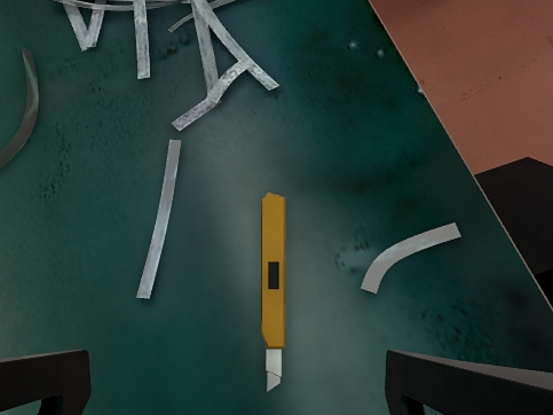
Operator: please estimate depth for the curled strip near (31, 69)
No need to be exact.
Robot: About 33cm
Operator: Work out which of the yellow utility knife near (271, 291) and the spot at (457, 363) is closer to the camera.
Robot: The spot at (457, 363)
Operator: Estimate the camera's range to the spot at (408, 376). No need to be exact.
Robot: About 9cm
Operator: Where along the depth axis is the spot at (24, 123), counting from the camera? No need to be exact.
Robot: About 31cm
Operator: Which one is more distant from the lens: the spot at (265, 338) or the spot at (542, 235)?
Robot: The spot at (542, 235)
